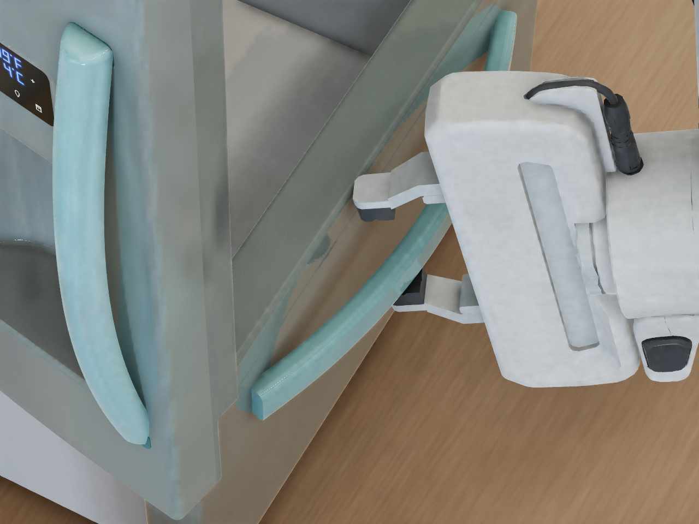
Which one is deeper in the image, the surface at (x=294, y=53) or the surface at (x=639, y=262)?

The surface at (x=294, y=53).

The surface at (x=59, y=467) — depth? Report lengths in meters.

1.32 meters.

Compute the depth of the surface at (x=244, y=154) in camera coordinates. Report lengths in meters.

1.48 meters.

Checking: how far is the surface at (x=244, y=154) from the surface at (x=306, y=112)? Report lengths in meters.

0.05 meters.

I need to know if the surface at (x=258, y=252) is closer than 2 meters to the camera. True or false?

True.

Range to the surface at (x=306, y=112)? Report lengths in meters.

1.50 meters.

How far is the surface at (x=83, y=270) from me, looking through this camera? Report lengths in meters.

0.97 meters.

